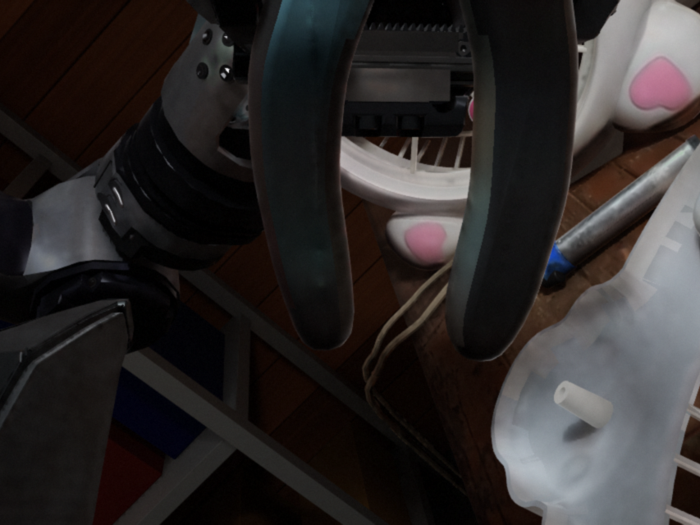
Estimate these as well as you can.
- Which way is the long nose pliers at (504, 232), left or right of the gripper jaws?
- Right
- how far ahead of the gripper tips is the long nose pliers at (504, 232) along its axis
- Around 41 millimeters
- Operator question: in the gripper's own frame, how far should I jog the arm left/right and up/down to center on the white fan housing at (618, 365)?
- Right 63 millimeters / down 99 millimeters
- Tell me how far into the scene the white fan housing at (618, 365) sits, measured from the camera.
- Around 263 millimeters
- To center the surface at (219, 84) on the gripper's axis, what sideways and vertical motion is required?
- Left 65 millimeters / down 43 millimeters
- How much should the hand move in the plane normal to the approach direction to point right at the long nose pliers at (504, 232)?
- Right 14 millimeters / down 11 millimeters
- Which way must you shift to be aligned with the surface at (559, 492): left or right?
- Right
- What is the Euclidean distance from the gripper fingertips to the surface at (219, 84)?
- Around 229 millimeters
